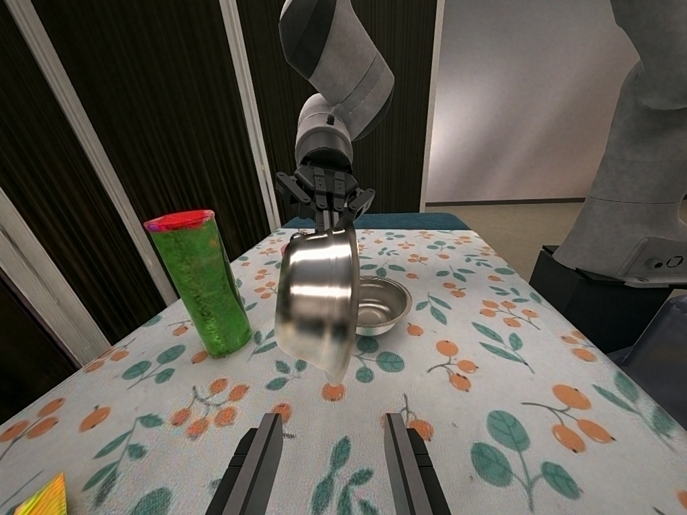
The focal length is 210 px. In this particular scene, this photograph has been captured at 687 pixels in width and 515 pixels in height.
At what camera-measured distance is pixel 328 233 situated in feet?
0.52

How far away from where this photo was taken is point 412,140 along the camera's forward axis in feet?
4.12

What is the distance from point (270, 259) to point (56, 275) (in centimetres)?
38.0

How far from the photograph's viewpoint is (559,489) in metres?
0.17

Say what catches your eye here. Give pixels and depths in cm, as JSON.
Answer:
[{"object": "steel bowl", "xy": [319, 294], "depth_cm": 12.8}]

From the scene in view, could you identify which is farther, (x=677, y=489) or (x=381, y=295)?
(x=381, y=295)

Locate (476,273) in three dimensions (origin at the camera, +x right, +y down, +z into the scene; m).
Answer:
(0.286, 0.034, 0.461)

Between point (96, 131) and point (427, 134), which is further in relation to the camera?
point (427, 134)

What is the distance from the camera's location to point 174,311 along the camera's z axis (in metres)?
0.41

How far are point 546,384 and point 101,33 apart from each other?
1.23m

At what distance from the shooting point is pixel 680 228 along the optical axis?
0.36 m

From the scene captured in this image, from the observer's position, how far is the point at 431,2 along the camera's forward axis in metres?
1.01

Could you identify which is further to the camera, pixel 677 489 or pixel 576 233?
pixel 576 233

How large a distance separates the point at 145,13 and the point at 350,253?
103.2 cm

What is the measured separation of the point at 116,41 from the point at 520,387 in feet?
3.92

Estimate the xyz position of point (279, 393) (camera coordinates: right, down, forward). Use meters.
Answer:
(-0.075, 0.161, 0.251)

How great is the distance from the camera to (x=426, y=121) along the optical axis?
1.22m

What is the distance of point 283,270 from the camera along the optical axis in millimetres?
140
